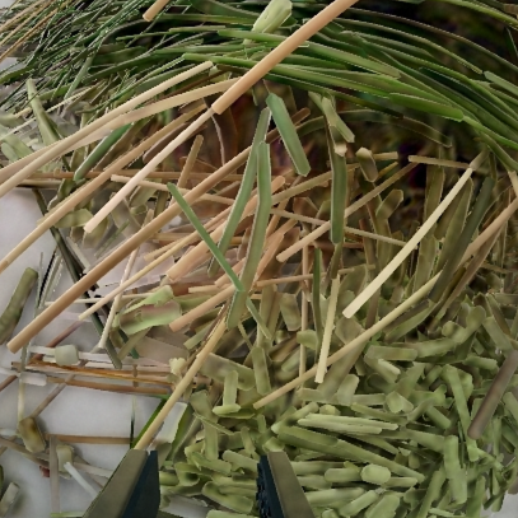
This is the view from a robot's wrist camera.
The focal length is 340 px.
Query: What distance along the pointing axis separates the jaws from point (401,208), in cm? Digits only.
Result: 6.4
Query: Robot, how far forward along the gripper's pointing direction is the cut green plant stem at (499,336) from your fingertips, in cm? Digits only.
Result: 3.5
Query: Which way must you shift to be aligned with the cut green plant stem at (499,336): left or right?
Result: right
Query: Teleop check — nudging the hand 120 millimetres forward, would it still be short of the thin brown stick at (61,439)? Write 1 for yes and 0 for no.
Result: 0
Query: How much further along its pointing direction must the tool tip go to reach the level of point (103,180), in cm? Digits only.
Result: 2.2
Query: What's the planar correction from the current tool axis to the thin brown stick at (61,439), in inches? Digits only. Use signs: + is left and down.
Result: 3.2, 0.9
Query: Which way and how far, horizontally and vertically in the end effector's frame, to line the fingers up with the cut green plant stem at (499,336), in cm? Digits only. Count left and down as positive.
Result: -14.6, -3.0
